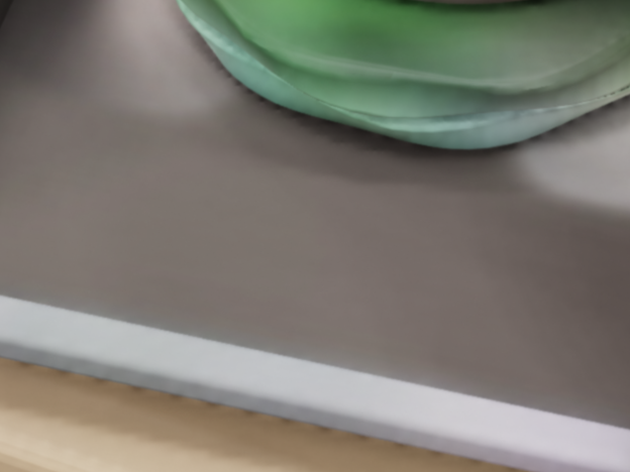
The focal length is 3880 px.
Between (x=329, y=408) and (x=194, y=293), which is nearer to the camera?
(x=329, y=408)

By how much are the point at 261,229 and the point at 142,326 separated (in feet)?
0.138

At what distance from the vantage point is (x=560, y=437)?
50.0cm

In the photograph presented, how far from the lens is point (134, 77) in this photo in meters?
0.569

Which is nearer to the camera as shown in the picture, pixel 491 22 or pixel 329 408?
pixel 329 408

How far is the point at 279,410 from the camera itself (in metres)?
0.506

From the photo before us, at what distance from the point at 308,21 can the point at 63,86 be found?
40 mm

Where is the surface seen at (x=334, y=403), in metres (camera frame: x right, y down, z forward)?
(0.003, 0.022, 0.503)

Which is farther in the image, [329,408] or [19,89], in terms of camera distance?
[19,89]

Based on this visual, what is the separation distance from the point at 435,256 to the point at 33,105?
0.065 metres

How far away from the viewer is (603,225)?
550 mm

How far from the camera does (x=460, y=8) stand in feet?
1.817

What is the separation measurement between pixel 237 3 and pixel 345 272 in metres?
0.042

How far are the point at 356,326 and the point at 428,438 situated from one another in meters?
0.039

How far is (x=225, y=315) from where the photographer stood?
0.539 m

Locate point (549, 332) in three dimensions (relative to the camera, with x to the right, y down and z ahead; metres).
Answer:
(0.033, 0.013, 0.537)

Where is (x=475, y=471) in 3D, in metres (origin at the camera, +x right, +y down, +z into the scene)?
(0.022, 0.032, 0.524)

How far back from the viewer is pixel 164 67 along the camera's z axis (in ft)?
1.872

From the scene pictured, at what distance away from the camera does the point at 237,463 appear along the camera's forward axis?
52.5 centimetres

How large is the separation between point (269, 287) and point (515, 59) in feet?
0.156

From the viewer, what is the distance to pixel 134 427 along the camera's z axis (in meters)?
0.529
